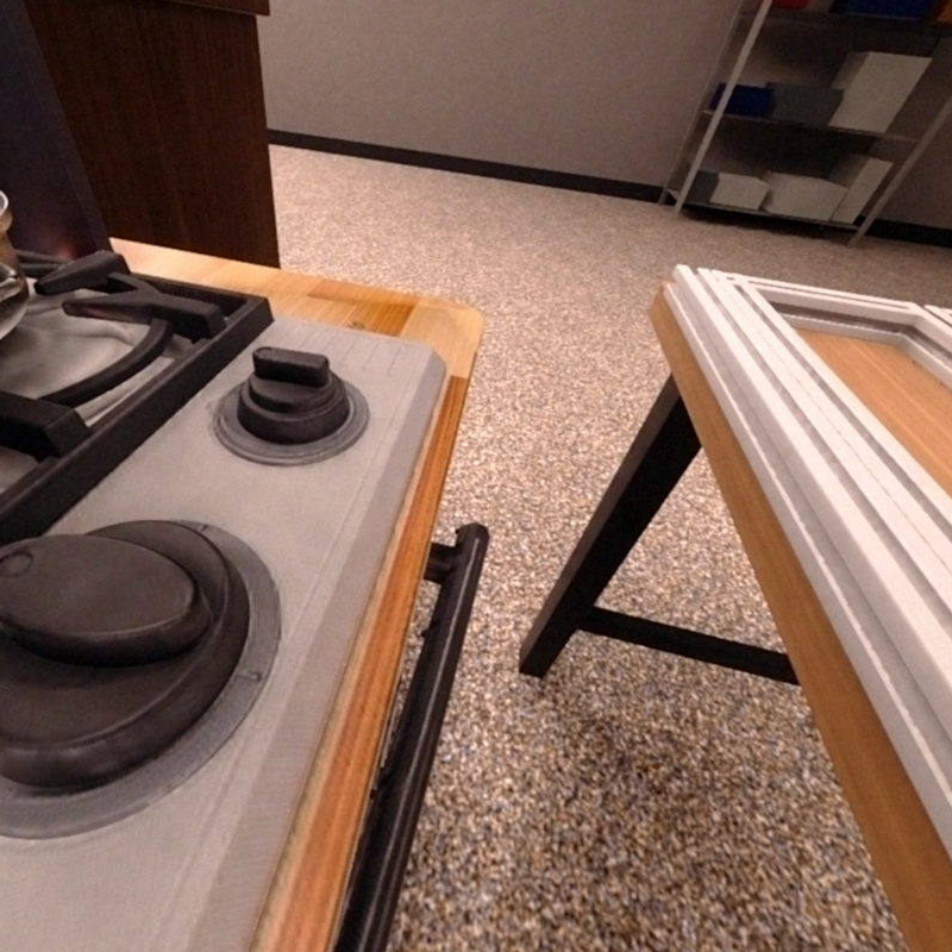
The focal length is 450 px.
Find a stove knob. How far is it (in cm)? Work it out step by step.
Location: (163, 636)
Edges: (82, 534), (123, 772)
Apparent span = √((123 − 82)² + (772 − 534)²) = 242 px
Actual span ≈ 3.9 cm
Depth = focal length × actual span ÷ apparent span = 450 × 3.9 ÷ 242 = 7.3 cm
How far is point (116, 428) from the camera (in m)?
0.12
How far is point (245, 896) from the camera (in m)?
0.07
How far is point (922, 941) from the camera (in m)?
0.09
